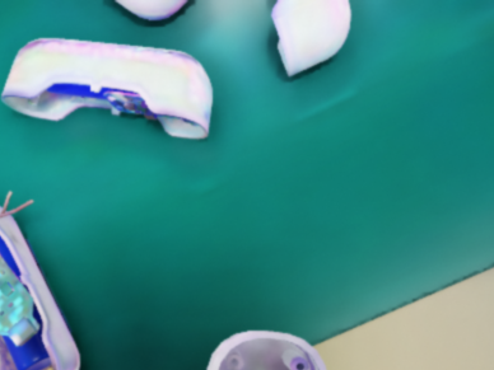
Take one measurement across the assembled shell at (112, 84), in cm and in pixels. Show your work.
Actual size ~ 8.8 cm
Opposite edges: (10, 71), (212, 98)
Size in pixels = sqrt((212 - 10)**2 + (98 - 71)**2) = 204 px
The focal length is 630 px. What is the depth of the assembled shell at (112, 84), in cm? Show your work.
Depth = focal length * actual size / size in pixels = 630 * 8.8 / 204 = 27.2 cm
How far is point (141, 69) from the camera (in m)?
0.253
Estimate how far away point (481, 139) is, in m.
0.247
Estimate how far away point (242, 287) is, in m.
0.254
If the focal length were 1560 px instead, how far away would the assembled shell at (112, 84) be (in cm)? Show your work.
Depth = focal length * actual size / size in pixels = 1560 * 8.8 / 204 = 67.3 cm
